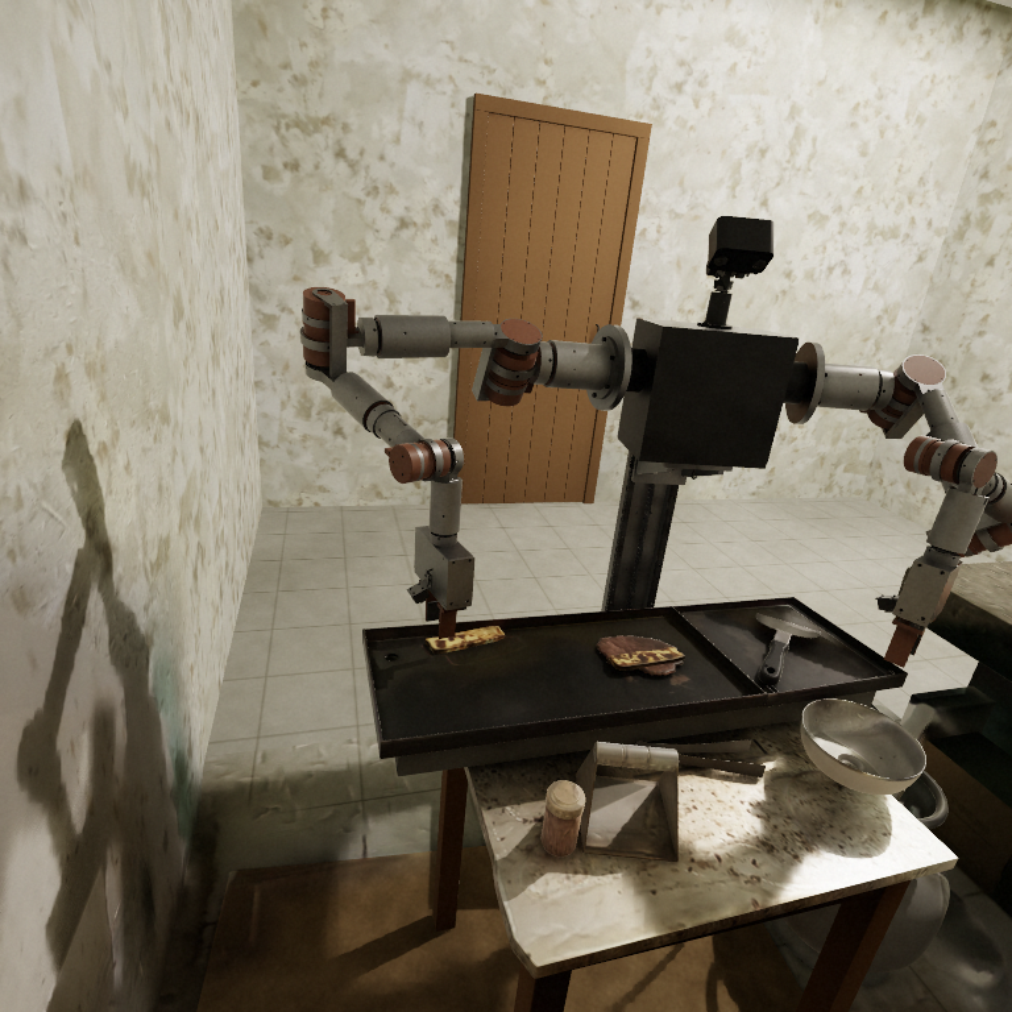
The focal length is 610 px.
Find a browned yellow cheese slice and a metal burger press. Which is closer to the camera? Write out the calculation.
Browned yellow cheese slice: at (482, 633), depth ≈ 106.7 cm
Metal burger press: at (619, 816), depth ≈ 81.9 cm
Comparison: 81.9 < 106.7
Closer to the camera: metal burger press
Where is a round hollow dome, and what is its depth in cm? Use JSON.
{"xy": [829, 730], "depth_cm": 96.9}
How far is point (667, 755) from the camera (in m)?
0.779
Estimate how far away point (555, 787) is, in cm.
75.3
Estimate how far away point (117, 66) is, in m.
1.120
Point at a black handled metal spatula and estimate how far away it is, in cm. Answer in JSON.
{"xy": [770, 666], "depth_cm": 100.7}
